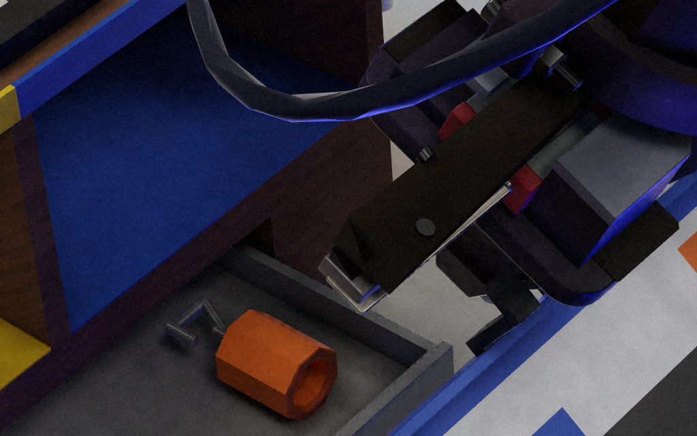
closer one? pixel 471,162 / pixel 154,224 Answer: pixel 471,162
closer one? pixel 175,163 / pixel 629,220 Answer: pixel 629,220
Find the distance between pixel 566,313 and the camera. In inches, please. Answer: 21.4
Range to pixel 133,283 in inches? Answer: 22.3
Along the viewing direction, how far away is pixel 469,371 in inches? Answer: 20.4
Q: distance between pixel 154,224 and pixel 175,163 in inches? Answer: 0.8
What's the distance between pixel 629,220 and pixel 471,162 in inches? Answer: 1.7
